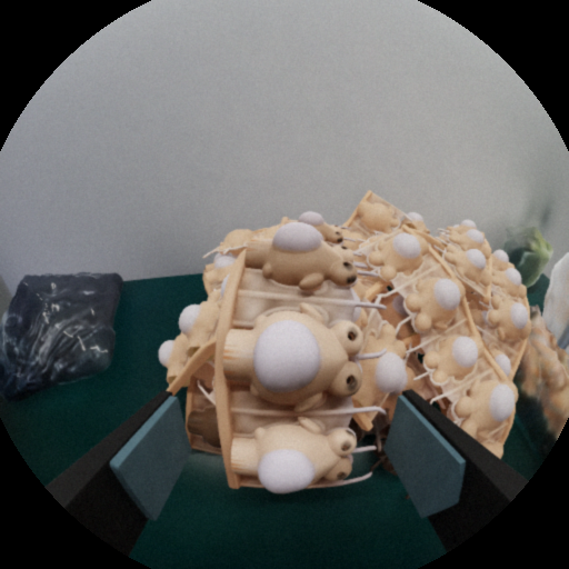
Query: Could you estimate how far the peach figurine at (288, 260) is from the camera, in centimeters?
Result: roughly 7.6 cm
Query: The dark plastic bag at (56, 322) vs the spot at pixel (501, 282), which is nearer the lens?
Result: the spot at pixel (501, 282)
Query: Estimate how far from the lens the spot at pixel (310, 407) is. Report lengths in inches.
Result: roughly 2.4 in
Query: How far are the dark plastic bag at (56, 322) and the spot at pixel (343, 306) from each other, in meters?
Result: roughly 0.278 m
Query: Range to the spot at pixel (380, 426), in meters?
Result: roughly 0.107 m
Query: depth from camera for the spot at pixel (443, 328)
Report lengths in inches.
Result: roughly 4.1 in
